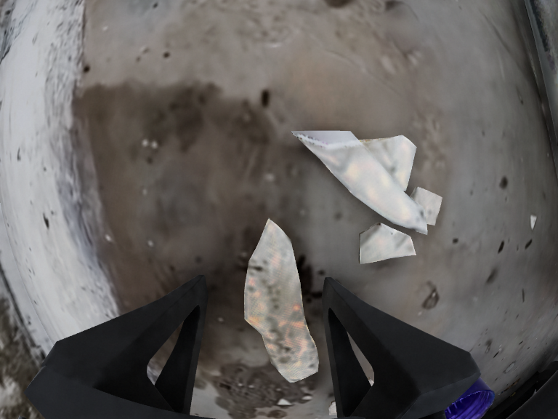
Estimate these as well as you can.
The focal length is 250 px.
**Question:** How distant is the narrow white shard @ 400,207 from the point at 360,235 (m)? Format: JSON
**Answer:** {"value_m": 0.023}

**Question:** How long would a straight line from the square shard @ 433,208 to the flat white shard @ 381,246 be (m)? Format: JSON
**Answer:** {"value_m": 0.033}

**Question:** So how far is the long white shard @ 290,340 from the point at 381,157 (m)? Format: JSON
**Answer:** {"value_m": 0.099}

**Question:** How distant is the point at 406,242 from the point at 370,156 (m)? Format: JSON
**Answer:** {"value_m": 0.046}

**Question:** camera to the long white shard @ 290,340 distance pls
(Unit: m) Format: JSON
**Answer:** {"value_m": 0.116}

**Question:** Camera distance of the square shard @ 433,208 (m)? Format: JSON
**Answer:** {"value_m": 0.105}

